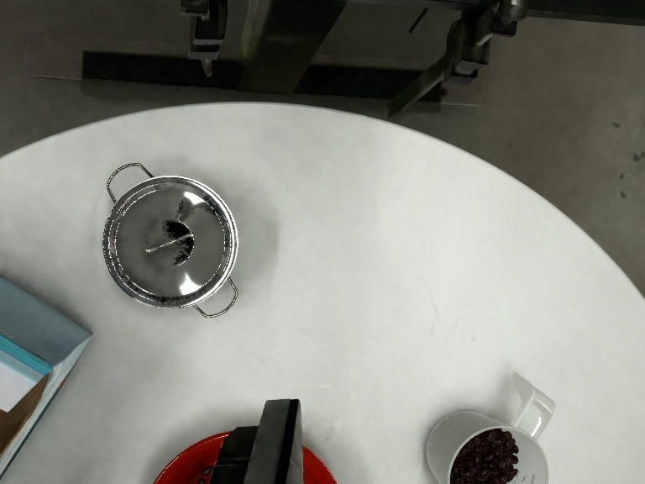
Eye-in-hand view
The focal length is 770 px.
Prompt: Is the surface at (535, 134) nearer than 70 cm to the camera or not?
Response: no

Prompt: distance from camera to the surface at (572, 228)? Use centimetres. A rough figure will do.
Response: 70 cm

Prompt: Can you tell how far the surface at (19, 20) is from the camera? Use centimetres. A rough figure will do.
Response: 132 cm

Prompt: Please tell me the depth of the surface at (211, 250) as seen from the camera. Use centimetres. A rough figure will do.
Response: 58 cm

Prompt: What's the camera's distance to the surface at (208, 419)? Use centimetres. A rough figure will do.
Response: 65 cm

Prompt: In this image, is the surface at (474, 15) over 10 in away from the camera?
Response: yes

